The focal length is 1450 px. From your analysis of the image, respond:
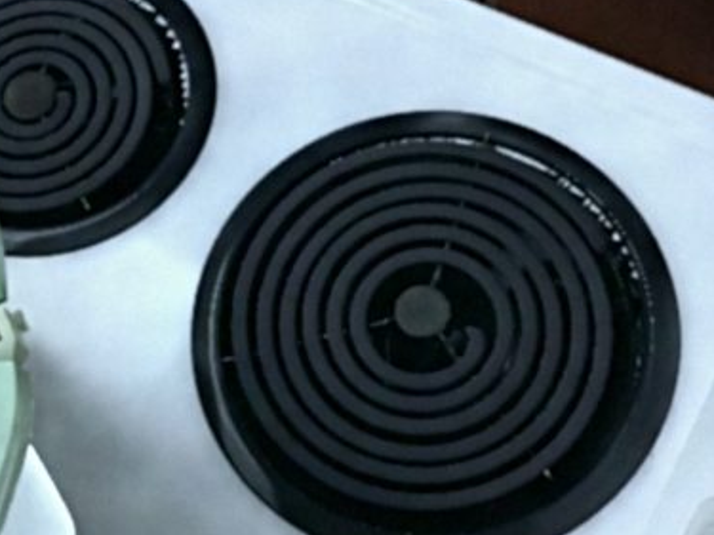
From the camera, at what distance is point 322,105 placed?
0.80 m

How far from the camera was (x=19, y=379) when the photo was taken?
17.89 inches

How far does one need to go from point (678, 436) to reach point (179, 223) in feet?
0.92

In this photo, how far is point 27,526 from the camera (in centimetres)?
54.5

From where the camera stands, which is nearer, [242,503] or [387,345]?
[242,503]

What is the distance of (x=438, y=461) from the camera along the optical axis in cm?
70.9

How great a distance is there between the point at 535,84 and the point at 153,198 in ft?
0.71

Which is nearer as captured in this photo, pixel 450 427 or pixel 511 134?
pixel 450 427

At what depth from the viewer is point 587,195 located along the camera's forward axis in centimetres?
76.3

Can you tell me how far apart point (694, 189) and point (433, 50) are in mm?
161

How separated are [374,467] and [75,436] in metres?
0.15

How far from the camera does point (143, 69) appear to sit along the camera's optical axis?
0.80m

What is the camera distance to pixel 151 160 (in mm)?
798

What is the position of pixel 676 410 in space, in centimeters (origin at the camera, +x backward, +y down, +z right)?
(-71.9, 7.0, 15.8)

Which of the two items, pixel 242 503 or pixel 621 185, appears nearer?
pixel 242 503

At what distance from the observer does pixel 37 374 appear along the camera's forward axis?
0.74 metres

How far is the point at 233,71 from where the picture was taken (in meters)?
0.81

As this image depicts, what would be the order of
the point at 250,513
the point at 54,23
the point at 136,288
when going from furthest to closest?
the point at 54,23 → the point at 136,288 → the point at 250,513

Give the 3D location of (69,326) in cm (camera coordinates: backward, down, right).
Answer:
(-75.3, 3.1, -15.1)

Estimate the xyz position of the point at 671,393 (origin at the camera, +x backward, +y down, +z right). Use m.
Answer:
(-0.719, 0.062, 0.155)

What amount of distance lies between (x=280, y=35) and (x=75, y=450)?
0.26 metres

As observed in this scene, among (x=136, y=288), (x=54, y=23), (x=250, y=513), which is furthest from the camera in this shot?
(x=54, y=23)

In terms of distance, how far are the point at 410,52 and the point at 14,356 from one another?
402mm
